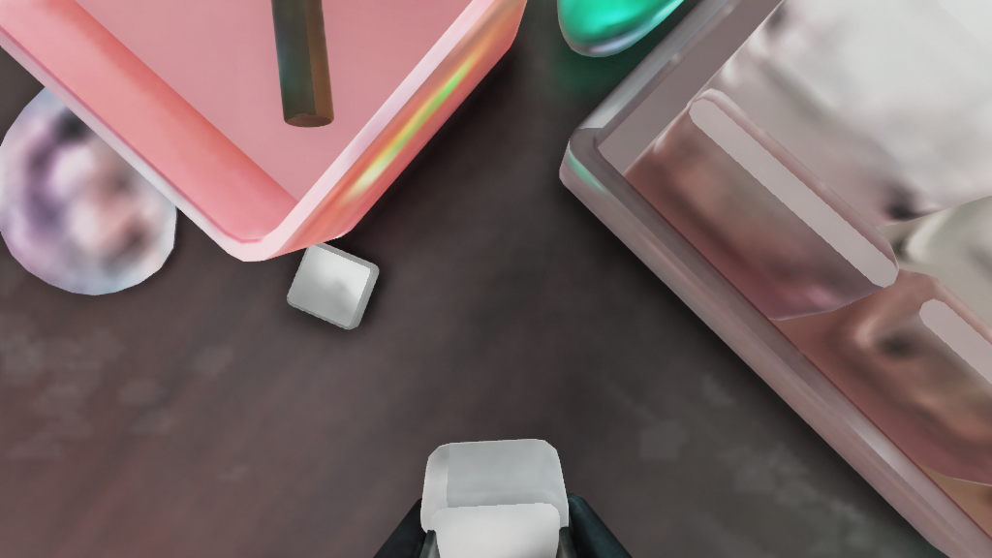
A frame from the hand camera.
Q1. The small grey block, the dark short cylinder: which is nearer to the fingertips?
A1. the small grey block

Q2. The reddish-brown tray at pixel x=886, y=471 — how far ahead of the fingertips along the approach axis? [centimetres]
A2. 2.5 centimeters

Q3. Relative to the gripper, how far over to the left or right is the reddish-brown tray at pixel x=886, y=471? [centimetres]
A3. right by 8.4 centimeters

